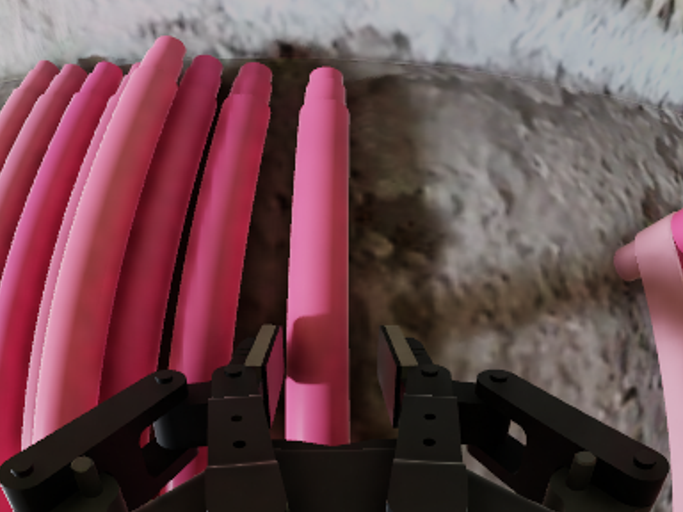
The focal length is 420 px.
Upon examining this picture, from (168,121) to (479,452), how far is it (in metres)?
0.181

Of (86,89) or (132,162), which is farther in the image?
(86,89)

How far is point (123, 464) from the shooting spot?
3.06 inches

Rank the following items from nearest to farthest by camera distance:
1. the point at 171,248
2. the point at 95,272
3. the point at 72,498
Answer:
the point at 72,498
the point at 95,272
the point at 171,248

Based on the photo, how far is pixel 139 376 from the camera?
144mm

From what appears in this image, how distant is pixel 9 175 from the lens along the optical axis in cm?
15.8

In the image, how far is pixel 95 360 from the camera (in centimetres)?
13.3

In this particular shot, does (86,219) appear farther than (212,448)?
Yes

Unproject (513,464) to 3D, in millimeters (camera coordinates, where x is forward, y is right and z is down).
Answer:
(94, 44, 56)

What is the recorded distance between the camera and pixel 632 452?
0.214 ft

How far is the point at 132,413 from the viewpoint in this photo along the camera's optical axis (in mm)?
84

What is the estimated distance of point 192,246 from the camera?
162 millimetres

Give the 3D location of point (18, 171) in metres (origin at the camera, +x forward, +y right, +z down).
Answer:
(0.161, -0.160, -0.039)

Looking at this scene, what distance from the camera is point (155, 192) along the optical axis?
0.538 feet

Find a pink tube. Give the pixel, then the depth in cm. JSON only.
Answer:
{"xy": [312, 216], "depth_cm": 16.9}

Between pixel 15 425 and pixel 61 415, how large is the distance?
1.91 inches

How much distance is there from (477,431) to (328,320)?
0.234 ft

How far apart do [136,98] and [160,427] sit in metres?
0.135
